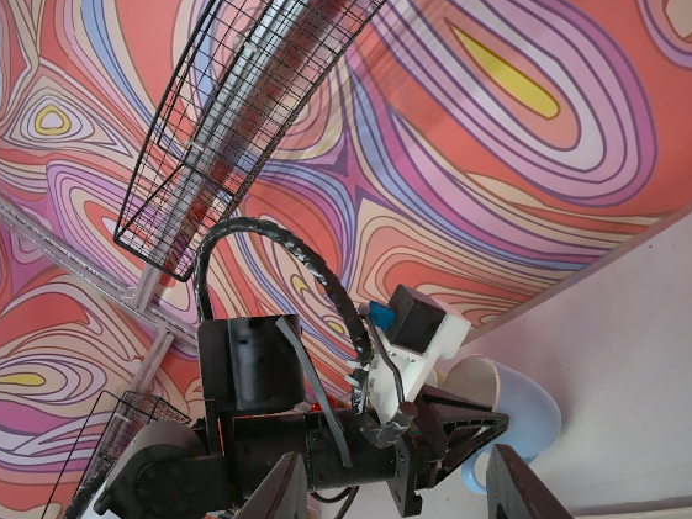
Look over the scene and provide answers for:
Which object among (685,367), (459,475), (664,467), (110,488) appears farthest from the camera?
(459,475)

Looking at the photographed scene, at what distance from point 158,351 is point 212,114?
1.713 feet

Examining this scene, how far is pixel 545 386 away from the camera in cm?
41.1

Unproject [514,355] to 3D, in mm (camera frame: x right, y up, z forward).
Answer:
(209, -117, 483)

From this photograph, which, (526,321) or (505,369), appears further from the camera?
(526,321)

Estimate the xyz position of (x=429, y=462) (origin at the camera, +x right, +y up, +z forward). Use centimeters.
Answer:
(5.2, -12.8, 24.0)

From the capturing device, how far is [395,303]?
0.258 metres

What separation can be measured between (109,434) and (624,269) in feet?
2.682

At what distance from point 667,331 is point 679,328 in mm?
12

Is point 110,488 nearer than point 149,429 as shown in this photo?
Yes

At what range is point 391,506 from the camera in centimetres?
49.8

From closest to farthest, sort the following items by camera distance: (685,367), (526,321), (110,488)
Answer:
1. (110,488)
2. (685,367)
3. (526,321)

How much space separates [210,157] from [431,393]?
1.181 feet

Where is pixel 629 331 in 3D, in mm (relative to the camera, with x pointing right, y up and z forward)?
(284, -67, 352)

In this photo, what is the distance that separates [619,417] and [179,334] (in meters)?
0.766

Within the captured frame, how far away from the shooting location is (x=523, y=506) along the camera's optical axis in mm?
63

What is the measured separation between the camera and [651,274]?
14.24 inches

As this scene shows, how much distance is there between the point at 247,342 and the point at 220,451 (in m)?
0.070

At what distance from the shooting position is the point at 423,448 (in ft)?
0.756

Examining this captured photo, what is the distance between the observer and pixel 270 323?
0.834 ft

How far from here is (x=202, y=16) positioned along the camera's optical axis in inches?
8.36

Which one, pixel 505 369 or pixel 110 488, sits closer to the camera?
pixel 110 488

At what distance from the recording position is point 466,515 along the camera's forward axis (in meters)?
0.387
